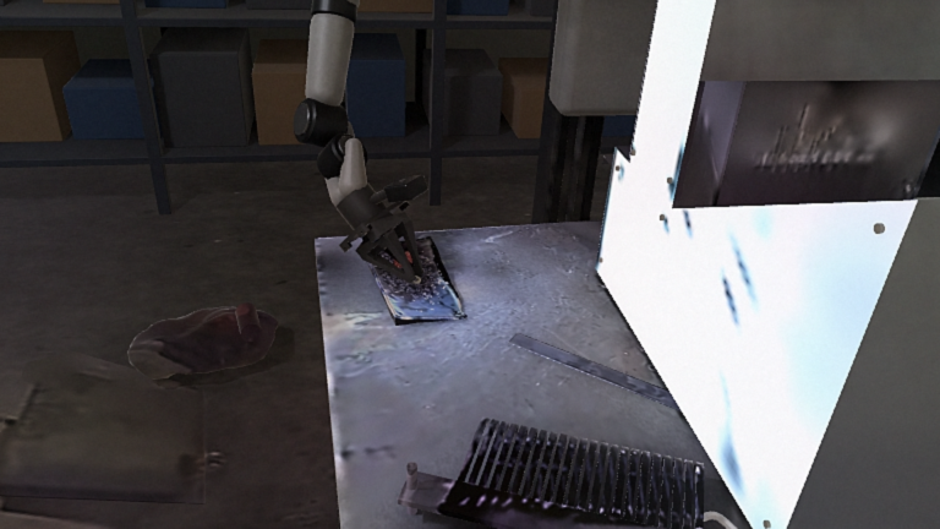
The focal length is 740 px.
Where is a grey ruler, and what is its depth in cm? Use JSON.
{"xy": [578, 361], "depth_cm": 92.8}
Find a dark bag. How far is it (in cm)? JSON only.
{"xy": [197, 345], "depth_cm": 199.8}
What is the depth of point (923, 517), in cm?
69.1
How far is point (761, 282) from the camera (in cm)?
68.2
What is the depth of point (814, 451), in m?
0.616
